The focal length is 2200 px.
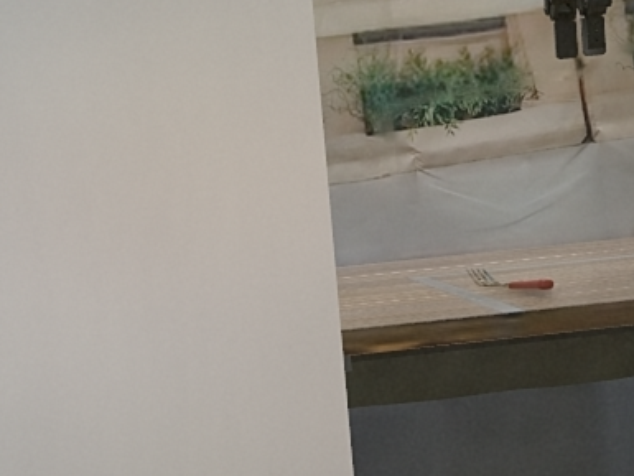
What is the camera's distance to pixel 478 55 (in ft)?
9.198

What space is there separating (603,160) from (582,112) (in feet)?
0.221

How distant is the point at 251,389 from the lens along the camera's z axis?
3.701 feet

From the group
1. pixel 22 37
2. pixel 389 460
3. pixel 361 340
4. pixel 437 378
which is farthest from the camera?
pixel 389 460

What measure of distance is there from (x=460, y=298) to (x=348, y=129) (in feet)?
1.954

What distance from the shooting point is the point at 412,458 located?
3514 mm

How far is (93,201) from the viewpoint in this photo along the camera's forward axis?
111.1 cm

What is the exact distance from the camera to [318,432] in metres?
1.135

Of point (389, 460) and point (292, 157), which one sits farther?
point (389, 460)

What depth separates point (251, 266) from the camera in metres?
1.125

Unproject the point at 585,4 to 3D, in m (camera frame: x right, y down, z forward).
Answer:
(0.258, -0.225, 2.113)

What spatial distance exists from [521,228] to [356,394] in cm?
29.9

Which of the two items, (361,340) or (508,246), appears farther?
(508,246)

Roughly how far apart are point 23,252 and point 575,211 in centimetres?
177.7

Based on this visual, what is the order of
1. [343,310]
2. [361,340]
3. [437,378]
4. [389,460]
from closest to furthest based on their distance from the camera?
[361,340]
[343,310]
[437,378]
[389,460]

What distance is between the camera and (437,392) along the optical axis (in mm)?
2799

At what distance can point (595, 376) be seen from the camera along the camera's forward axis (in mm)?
2828

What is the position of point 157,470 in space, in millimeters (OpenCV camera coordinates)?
(-81, 118, 1122)

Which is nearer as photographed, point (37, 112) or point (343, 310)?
point (37, 112)

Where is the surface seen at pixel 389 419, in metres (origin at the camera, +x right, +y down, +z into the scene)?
(0.116, 0.289, 3.506)

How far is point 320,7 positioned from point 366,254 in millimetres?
315

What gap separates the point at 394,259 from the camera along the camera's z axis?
2781 millimetres

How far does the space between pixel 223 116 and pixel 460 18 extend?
1.711 meters
